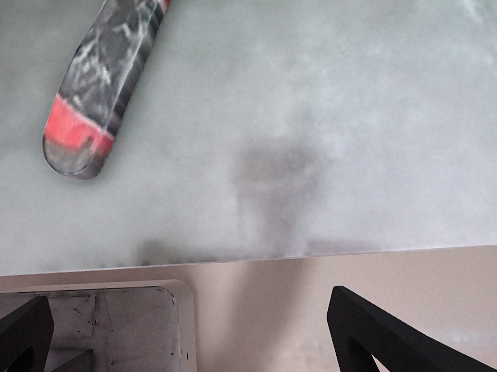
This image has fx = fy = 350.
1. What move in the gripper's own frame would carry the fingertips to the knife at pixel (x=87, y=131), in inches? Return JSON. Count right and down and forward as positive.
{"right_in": -2.4, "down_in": -0.8, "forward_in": 4.7}
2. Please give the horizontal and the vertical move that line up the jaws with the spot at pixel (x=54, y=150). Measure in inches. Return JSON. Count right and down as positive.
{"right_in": -3.1, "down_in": -0.4}
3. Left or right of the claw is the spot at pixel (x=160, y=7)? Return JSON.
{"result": "left"}
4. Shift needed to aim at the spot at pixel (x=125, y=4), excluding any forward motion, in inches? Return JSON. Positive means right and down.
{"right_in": -1.5, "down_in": -3.4}
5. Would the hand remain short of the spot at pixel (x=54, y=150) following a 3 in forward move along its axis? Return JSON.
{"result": true}
